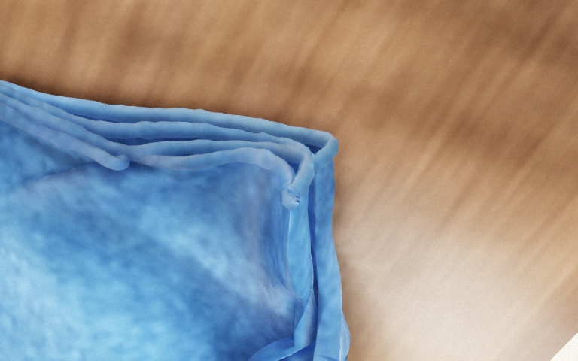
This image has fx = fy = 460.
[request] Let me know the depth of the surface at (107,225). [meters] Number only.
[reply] 0.084
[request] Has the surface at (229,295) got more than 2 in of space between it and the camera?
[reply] Yes.
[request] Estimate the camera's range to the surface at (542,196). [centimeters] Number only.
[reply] 8.2
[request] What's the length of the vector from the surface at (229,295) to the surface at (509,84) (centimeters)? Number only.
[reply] 6.2
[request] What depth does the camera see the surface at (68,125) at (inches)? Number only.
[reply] 3.0
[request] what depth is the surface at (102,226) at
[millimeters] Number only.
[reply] 84
